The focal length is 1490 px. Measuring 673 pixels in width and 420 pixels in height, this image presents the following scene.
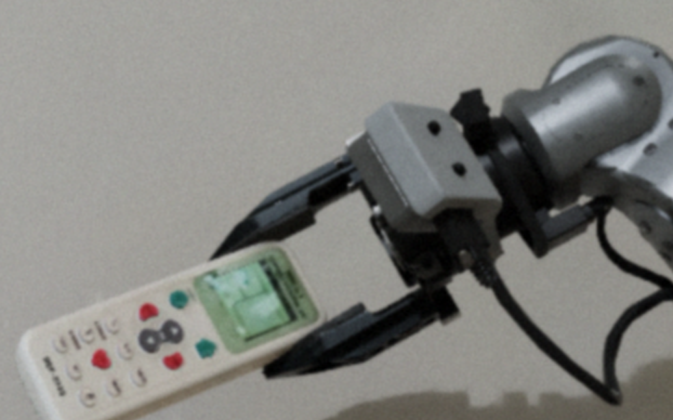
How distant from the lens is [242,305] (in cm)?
63.3

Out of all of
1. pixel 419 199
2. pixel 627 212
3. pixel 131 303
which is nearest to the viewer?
pixel 419 199

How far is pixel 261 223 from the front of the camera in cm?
64.6

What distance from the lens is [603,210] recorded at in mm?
645

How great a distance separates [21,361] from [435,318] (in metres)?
0.177

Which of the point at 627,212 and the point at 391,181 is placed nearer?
the point at 391,181

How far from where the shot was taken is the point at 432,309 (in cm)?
63.4

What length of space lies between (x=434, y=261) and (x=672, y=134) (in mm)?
110

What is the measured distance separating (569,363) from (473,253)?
56mm

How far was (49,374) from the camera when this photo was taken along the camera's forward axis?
23.34 inches

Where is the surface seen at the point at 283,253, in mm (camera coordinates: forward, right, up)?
(651, -23, -19)

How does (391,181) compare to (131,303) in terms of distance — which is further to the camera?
(131,303)

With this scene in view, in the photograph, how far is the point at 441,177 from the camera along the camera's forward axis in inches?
22.43

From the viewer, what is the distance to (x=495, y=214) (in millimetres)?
615

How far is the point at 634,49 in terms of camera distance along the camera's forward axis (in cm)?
64.4

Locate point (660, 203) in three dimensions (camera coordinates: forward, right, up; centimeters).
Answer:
(61.9, 13.2, 0.2)

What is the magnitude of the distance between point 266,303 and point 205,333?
0.104 feet
